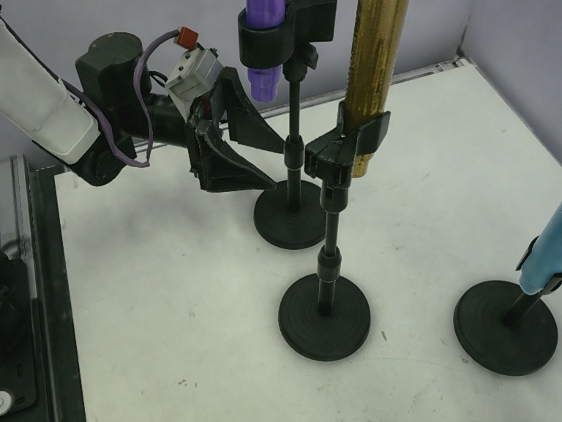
Query: Work out how far pixel <288, 306> is from the camera's viewpoint. Answer in centimeters. Answer in JSON.
Result: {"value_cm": 64.0}
Query: Compute the norm of the vector from pixel <288, 306> to the black microphone stand at <492, 323>. Answer in centimeters. Answer in JSON.
Result: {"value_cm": 23.5}
Query: What's farther from the viewpoint: pixel <435, 156> or the black microphone stand at <492, 323>? Answer in JSON.
Result: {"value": "pixel <435, 156>"}
Query: Which is at less depth: pixel <363, 92> or pixel <331, 349>? Answer in JSON.
Result: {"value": "pixel <363, 92>"}
Query: Please determine whether pixel <353, 28> is closer to the camera than pixel <180, 308>. Answer in JSON.
Result: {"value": false}
Query: Taking depth into account, what's the distance between pixel <353, 28> and pixel <435, 156> (centimeters)? Answer in JSON.
Result: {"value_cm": 24.4}
Query: If I'm looking through this camera, how far away is pixel <59, 301> (centimeters)? Answer in JSON.
Result: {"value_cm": 68.2}
